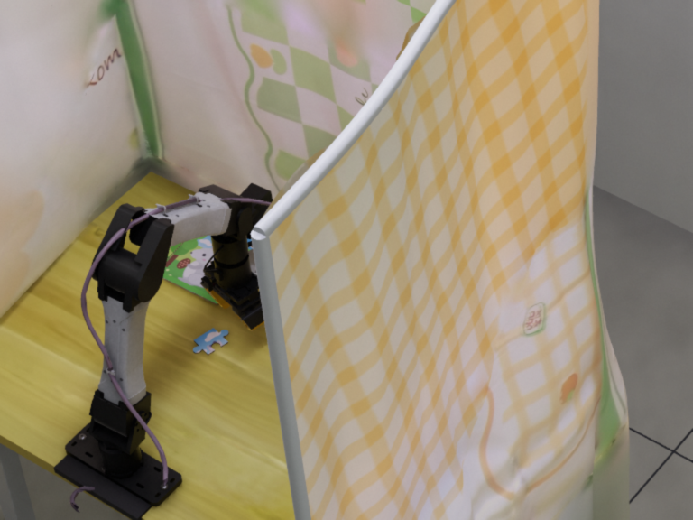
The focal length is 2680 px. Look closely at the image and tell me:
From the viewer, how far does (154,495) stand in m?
4.215

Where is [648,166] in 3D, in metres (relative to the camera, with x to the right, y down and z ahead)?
(0.618, -0.191, 5.486)

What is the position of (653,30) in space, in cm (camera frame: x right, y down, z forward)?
(59.6, -44.6, 520.1)

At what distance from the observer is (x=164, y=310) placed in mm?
4501

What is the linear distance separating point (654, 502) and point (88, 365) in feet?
4.025

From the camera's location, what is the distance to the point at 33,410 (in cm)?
437.4

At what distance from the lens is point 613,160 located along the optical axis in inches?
218.47

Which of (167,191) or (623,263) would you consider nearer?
(167,191)

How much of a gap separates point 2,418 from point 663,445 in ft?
4.654

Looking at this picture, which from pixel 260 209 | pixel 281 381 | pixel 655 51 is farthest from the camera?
pixel 655 51

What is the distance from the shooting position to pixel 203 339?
444.4cm

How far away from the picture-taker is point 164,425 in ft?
14.203

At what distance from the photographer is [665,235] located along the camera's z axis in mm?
5533

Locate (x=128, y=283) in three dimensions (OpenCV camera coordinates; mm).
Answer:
(-327, 36, 4019)

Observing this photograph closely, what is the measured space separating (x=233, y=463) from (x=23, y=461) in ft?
3.601

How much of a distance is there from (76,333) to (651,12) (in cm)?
138.6

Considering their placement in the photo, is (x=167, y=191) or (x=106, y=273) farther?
(x=167, y=191)

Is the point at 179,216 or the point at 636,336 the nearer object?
the point at 179,216

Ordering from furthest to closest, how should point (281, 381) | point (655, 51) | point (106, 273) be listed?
point (655, 51) → point (106, 273) → point (281, 381)

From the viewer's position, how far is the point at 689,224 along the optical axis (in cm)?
551.9

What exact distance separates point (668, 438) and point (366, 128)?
7.285 feet

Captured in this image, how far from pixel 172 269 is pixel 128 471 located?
454mm

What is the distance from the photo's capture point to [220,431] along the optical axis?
431.0 centimetres
